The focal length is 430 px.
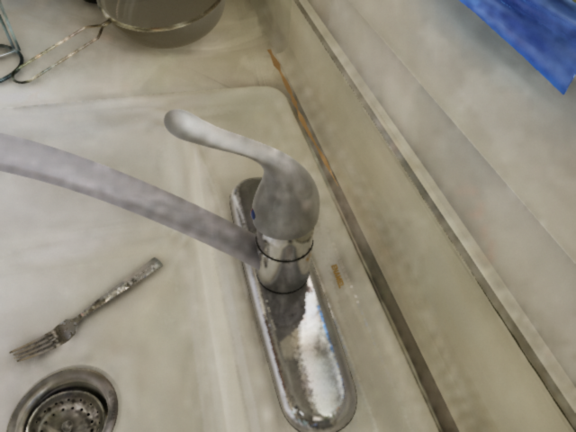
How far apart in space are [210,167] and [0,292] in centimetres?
34.3

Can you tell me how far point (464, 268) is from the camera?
1.014 ft

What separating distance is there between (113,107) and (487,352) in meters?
0.474

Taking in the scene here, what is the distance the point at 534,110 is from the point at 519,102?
11 mm

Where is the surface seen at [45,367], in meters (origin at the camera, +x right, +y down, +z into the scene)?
(-0.290, 0.181, 0.508)

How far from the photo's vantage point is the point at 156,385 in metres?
0.501

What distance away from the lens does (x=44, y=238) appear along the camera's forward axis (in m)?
0.591

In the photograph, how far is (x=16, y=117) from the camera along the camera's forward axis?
0.494 meters

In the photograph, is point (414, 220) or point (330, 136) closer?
point (414, 220)

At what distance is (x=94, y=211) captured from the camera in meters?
0.586

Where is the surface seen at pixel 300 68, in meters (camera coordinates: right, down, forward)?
(0.018, -0.215, 0.621)

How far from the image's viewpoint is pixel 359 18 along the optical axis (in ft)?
1.465

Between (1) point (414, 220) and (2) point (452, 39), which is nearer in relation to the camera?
(2) point (452, 39)

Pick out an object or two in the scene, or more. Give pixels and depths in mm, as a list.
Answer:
- faucet spout [234, 243]: 322 mm
- sieve [202, 15]: 619 mm
- wire rack [4, 54]: 606 mm
- fork [67, 325]: 537 mm
- faucet handle [276, 214]: 284 mm

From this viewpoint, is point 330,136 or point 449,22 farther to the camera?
point 330,136

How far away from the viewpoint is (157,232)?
62.7 centimetres

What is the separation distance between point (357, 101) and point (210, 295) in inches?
10.60

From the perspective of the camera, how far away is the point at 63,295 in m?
0.566
